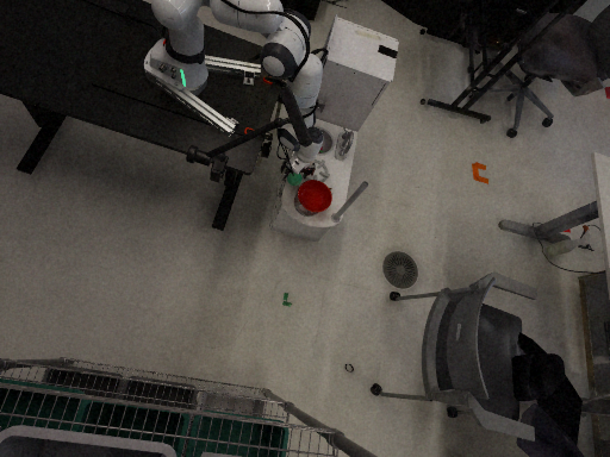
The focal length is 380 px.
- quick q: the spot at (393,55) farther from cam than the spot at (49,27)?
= yes
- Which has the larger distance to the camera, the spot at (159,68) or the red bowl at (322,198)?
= red bowl at (322,198)
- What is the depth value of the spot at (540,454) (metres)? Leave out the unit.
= 1.56
